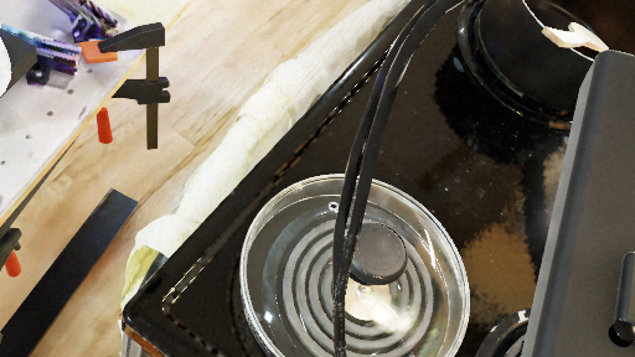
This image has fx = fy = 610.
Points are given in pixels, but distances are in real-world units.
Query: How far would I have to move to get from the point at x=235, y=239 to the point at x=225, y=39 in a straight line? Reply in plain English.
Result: Approximately 143.5 centimetres.
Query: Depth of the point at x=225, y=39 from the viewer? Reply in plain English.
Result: The point at x=225, y=39 sits about 188.7 centimetres away.
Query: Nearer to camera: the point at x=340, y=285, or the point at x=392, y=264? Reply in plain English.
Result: The point at x=340, y=285, it seems.
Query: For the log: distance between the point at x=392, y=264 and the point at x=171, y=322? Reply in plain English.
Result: Close to 18.3 centimetres.
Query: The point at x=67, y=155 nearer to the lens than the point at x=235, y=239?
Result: no
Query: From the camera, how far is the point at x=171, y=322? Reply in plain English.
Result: About 49.4 centimetres from the camera.
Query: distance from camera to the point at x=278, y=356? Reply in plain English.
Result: I'd estimate 47.5 centimetres.
